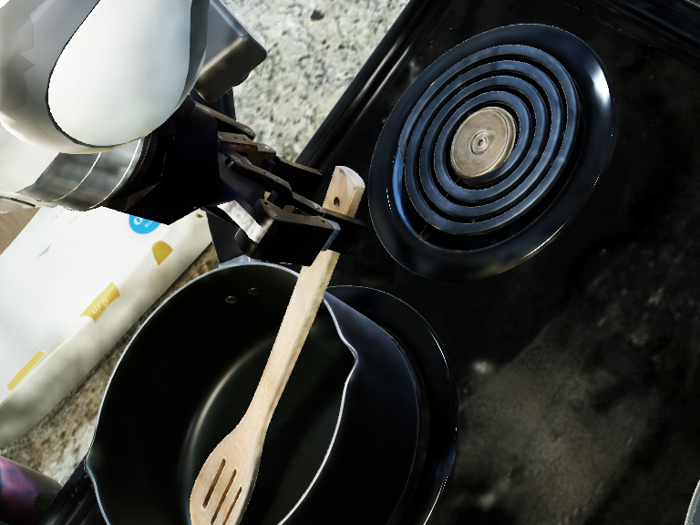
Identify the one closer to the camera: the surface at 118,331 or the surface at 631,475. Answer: The surface at 631,475 is closer to the camera.
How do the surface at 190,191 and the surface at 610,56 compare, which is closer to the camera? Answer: I'd say the surface at 190,191.
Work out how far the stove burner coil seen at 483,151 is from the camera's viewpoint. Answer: Somewhere near 1.25 metres.
